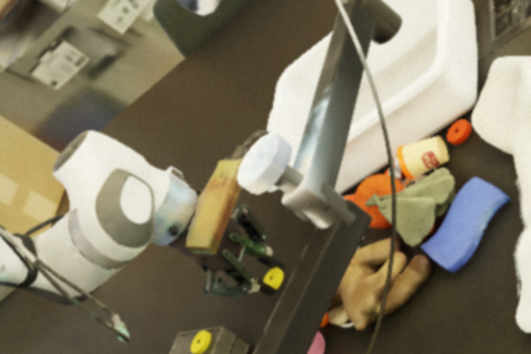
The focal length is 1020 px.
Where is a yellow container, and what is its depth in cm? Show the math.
Position in the image: (422, 152)
Endpoints: (404, 163), (445, 146)
Size in pixels = √((445 − 404)² + (163 − 146)²) = 44 px
Physical size ≈ 6.1 cm
Depth = focal length × physical size ÷ size in pixels = 1020 × 6.1 ÷ 44 = 141.4 cm
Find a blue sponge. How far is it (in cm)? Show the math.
Position in the image: (477, 208)
Endpoints: (438, 263), (492, 184)
Size in pixels = √((492 − 438)² + (263 − 184)²) = 96 px
Physical size ≈ 11.4 cm
Depth = focal length × physical size ÷ size in pixels = 1020 × 11.4 ÷ 96 = 121.1 cm
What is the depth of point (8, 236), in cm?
99.1
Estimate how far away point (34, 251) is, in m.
1.243
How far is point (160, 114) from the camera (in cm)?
232.7
